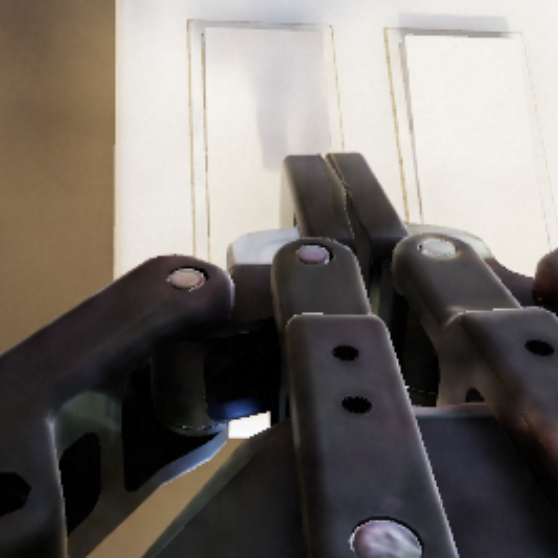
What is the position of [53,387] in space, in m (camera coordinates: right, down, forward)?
(-0.025, 0.012, 0.098)

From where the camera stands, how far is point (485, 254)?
14.0cm

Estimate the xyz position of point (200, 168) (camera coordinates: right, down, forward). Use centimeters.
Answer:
(-1.7, -2.3, 18.9)

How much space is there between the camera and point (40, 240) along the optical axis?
7.27 inches

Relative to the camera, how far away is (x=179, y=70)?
19.4 cm

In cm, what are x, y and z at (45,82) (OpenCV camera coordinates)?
(-5.2, -4.4, 19.4)

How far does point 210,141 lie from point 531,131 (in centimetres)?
7.3

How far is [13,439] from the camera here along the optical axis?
9.1cm

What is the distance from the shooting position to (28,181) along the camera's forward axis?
0.19 m

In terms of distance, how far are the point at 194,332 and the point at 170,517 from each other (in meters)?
0.07

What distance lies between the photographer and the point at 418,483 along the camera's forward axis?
0.274 ft

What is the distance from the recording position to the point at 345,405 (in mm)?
92

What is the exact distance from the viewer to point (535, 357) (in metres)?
0.10

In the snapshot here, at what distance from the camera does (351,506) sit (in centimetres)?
8.0
